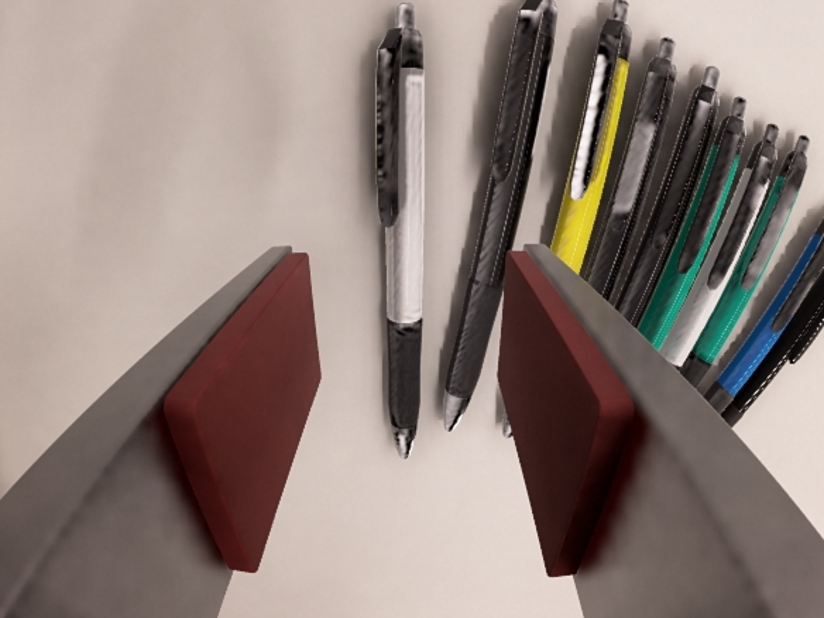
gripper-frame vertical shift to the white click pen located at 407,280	Down: 12 mm
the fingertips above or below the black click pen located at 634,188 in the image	Below
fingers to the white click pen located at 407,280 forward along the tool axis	51 mm
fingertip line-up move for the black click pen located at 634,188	Right: 60 mm, up: 17 mm
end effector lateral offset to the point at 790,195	Right: 124 mm
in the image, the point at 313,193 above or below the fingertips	Above
